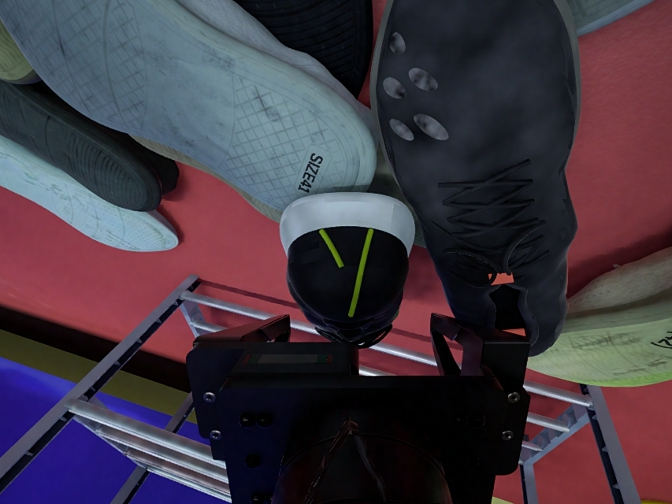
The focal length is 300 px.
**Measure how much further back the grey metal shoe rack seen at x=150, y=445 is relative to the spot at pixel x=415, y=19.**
227mm

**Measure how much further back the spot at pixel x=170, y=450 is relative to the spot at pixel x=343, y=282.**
195mm

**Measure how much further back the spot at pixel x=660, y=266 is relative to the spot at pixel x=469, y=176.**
43mm

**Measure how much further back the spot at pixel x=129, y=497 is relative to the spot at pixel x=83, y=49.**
277mm

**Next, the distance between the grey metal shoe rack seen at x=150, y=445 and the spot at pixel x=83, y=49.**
388mm

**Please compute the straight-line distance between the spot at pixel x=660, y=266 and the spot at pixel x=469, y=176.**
182mm

